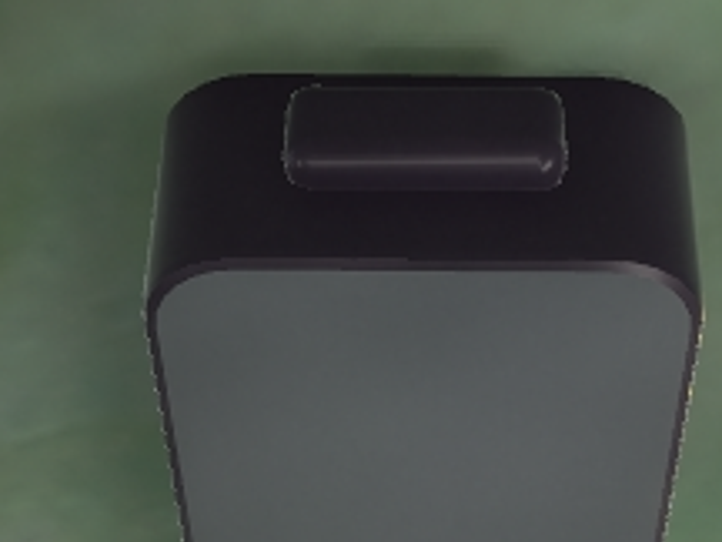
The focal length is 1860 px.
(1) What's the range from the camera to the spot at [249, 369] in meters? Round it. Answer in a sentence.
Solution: Its depth is about 0.15 metres.
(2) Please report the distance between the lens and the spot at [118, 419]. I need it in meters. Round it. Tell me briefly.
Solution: Estimated at 0.19 metres.
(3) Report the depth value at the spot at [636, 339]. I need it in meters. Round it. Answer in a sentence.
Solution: The depth is 0.15 metres.
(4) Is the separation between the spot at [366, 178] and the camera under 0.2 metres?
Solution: yes
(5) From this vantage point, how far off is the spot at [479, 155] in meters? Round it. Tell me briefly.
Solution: 0.14 metres or so.
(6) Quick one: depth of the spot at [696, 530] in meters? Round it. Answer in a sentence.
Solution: The depth is 0.21 metres.
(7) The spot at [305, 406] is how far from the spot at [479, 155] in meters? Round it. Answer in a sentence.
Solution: It comes to 0.03 metres.
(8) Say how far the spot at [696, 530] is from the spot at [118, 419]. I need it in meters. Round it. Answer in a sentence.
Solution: I get 0.06 metres.
